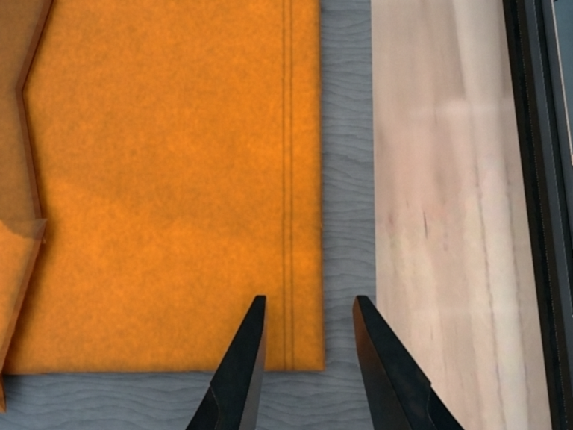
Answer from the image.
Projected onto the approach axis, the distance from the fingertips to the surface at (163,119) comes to 76 millimetres.
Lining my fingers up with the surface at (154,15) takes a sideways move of 77 millimetres left.
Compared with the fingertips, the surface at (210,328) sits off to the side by 45 millimetres left.
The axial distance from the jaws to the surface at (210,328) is 6 millimetres.
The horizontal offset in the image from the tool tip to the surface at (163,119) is 70 millimetres left.
